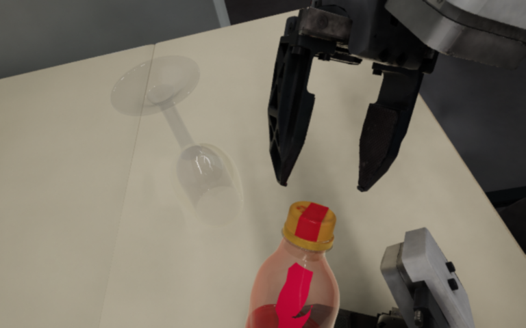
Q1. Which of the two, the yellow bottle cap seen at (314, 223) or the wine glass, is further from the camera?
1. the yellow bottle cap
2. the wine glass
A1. 2

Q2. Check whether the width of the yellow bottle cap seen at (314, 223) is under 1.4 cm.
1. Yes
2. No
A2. 2

